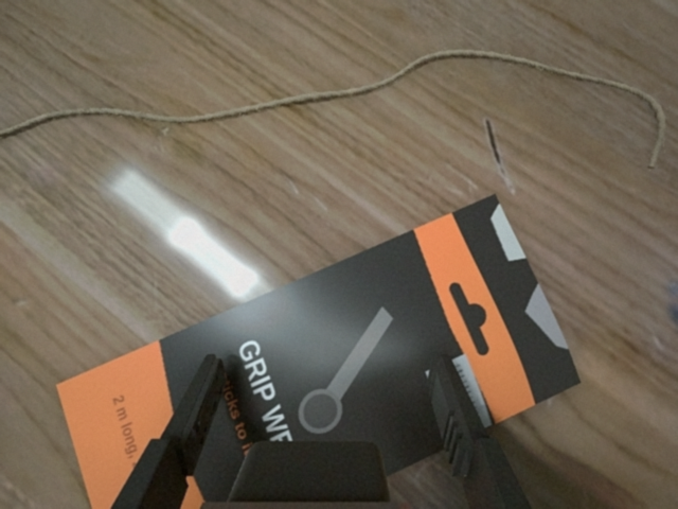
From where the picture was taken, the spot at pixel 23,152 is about 16.0 centimeters away.
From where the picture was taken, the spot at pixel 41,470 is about 14.2 centimeters away.
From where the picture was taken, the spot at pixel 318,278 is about 15.0 centimeters away.
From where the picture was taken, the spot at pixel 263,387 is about 14.3 centimeters away.
